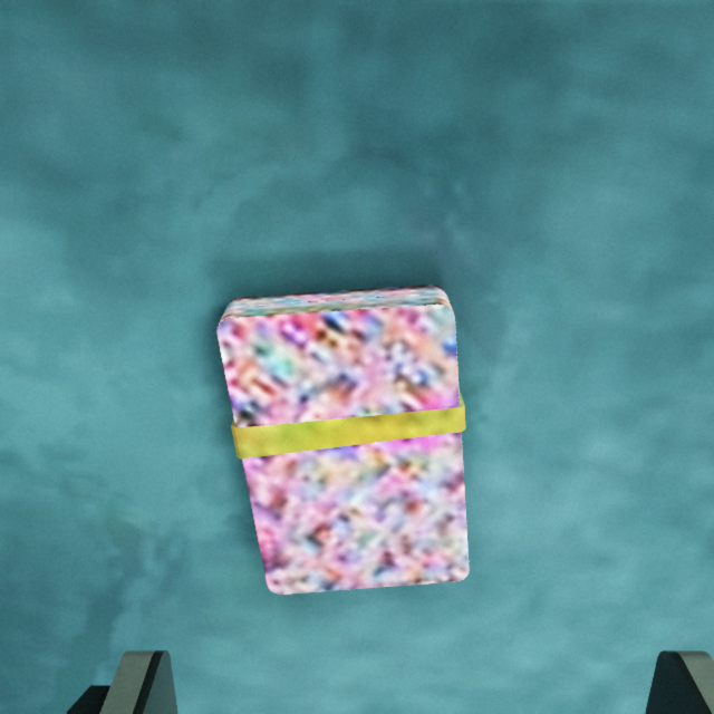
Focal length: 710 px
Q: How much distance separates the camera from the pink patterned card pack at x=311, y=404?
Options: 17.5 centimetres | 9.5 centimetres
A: 17.5 centimetres
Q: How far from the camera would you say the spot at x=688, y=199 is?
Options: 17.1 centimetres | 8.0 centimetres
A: 17.1 centimetres
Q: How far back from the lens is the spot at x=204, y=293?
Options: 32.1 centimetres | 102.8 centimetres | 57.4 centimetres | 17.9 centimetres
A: 17.9 centimetres
